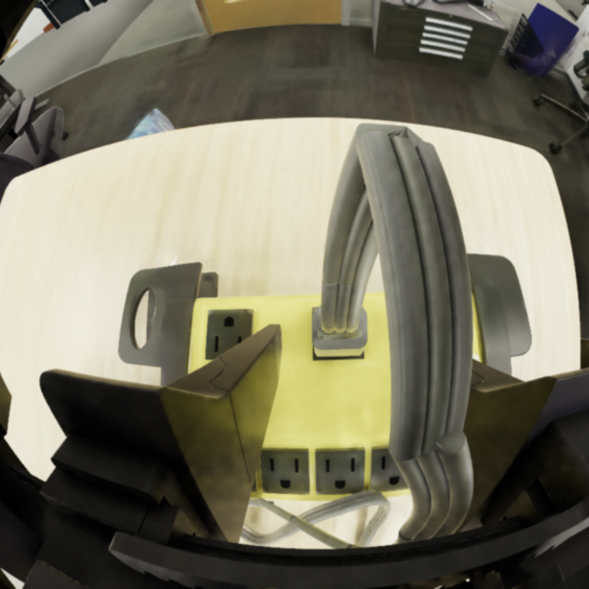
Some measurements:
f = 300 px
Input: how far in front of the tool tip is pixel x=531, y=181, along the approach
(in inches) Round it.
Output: 5 inches
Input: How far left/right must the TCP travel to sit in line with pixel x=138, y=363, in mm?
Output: Left 110 millimeters
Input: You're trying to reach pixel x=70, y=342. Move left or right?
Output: Left
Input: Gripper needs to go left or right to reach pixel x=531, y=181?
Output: Right
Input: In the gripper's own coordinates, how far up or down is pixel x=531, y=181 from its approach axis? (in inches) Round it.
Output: Up 3 inches
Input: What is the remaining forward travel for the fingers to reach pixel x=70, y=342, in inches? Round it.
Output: 3 inches
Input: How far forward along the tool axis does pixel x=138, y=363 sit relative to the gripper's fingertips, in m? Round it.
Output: 0.03 meters
